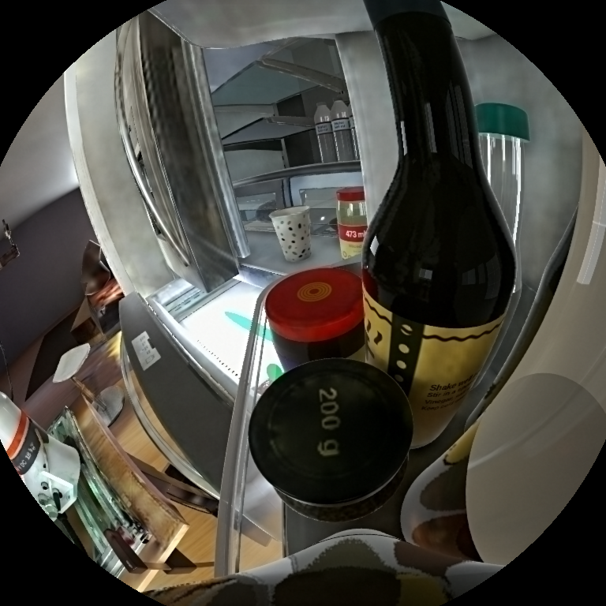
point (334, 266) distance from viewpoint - 16.6 cm
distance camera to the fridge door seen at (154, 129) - 29.2 cm
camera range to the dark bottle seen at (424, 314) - 6.1 cm
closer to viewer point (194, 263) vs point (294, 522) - point (294, 522)
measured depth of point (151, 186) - 43.6 cm
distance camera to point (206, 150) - 39.5 cm
